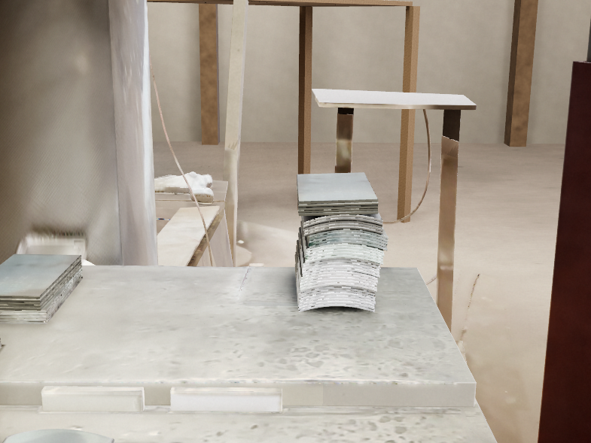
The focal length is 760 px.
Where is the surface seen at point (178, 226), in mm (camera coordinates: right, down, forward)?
(-263, 12, 1708)

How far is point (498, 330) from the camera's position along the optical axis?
7.441ft

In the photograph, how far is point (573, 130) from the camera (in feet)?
2.272

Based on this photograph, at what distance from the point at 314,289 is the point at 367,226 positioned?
7.2 centimetres

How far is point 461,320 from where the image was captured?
233.9 cm

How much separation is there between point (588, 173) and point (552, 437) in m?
0.267

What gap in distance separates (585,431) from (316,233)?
1.022ft

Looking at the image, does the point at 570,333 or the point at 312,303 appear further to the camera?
the point at 570,333

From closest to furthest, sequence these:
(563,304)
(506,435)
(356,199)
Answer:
(356,199) < (563,304) < (506,435)

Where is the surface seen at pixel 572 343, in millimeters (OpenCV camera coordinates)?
(256, 113, 711)

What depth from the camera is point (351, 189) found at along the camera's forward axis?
0.658 meters

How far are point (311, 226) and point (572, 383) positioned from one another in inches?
11.73

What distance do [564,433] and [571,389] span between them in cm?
4.7

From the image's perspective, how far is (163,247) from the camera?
1.553 metres

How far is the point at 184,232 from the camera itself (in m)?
1.661

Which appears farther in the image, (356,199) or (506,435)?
(506,435)

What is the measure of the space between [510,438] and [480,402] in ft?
0.544

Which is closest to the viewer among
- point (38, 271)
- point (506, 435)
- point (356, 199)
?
point (356, 199)

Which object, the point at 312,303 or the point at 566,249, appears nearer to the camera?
the point at 312,303

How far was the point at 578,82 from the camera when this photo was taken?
0.681m

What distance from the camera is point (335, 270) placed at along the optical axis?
2.108 feet

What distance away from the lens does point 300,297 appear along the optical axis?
25.61 inches

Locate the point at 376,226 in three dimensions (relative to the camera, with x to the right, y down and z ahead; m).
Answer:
(0.066, 0.004, 0.629)
